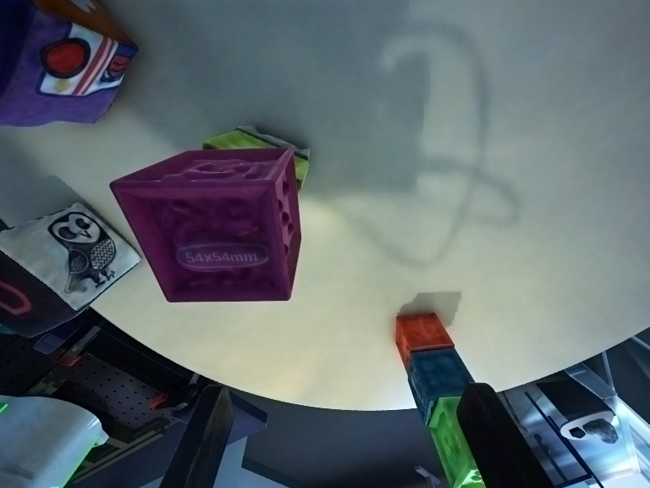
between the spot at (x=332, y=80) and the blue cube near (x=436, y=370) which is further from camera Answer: blue cube near (x=436, y=370)
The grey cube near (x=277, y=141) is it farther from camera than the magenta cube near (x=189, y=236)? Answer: yes
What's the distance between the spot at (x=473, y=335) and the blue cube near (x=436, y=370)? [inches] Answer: 5.5
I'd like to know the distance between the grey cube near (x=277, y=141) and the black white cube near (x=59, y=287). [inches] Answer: 8.5
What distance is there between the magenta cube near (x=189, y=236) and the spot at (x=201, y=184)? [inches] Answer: 1.0
